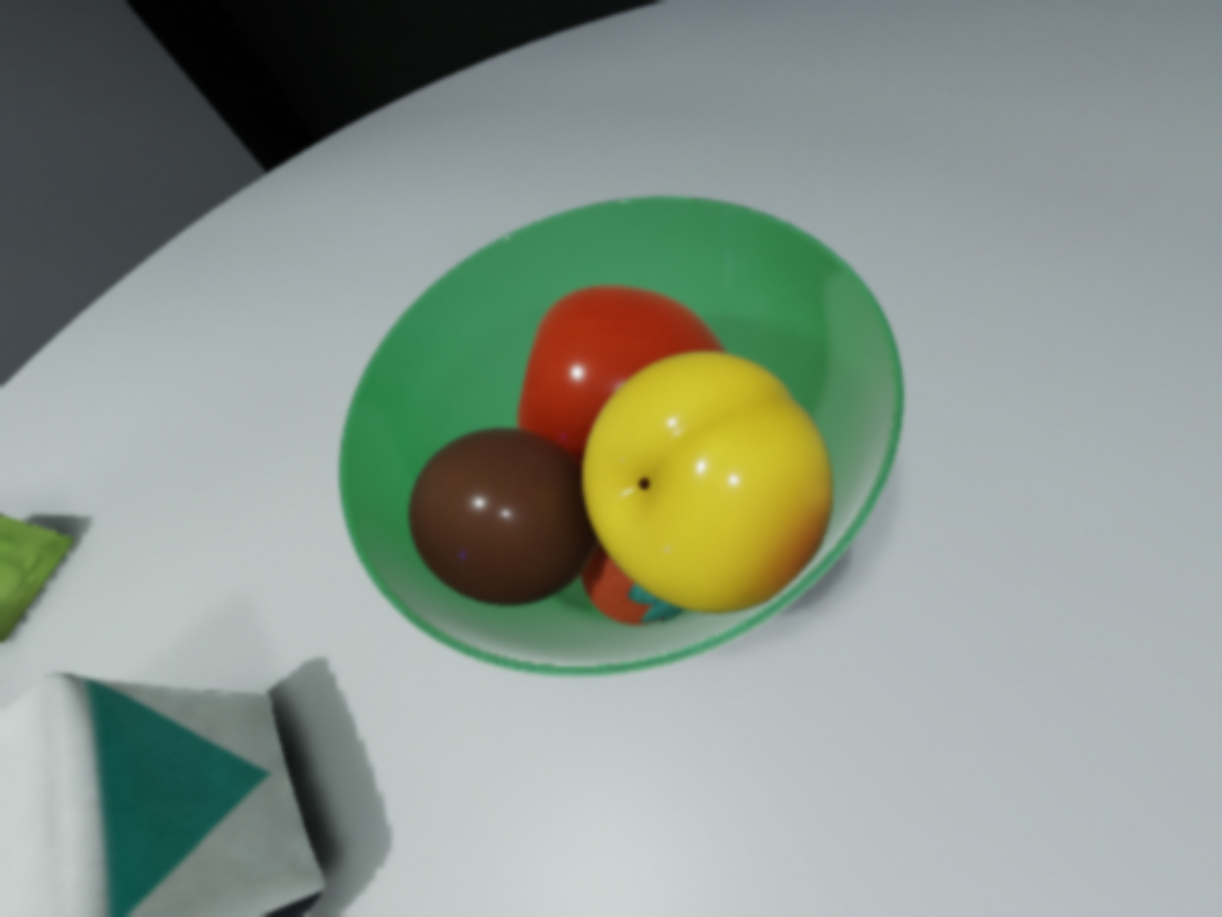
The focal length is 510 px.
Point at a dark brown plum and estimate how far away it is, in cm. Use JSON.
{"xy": [478, 490], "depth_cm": 12.5}
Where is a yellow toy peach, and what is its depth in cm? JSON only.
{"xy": [724, 454], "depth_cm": 9.8}
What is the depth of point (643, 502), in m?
0.111
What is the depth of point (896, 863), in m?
0.137
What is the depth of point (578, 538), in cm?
13.4
